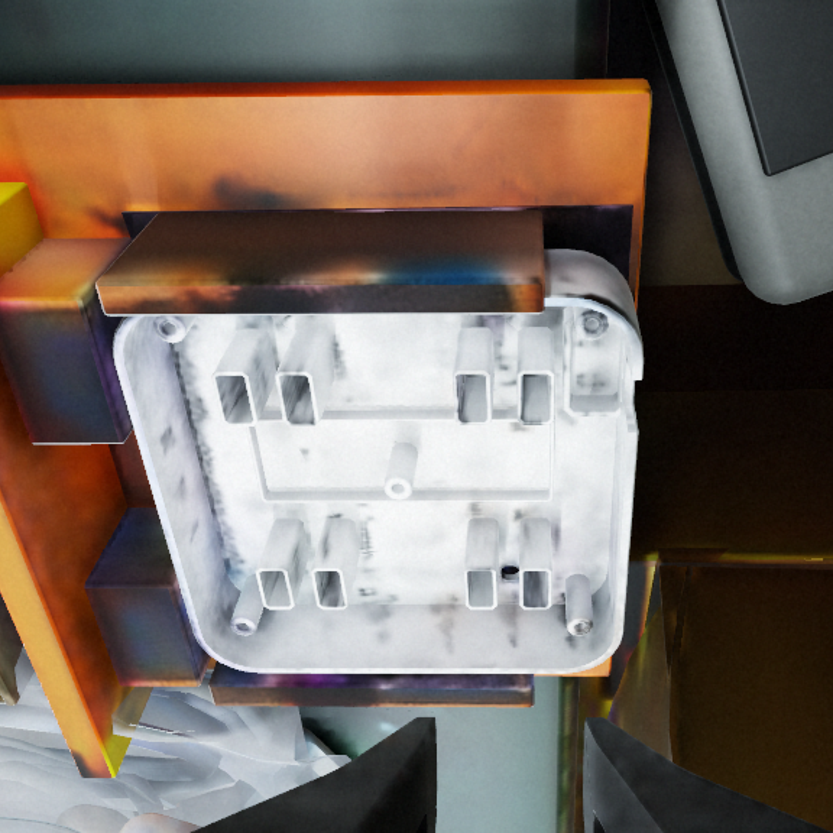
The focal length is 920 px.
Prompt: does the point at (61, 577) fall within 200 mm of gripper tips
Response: Yes.

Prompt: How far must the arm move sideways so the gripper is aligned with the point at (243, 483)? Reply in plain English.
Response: I need to move sideways to line up with the point at (243, 483), and the move is 66 mm left.

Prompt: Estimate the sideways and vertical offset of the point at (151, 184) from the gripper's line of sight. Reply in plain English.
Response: The in-plane displacement between the gripper axis and the point at (151, 184) amounts to 74 mm left and 82 mm up.

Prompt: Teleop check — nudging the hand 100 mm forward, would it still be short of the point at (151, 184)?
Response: No.

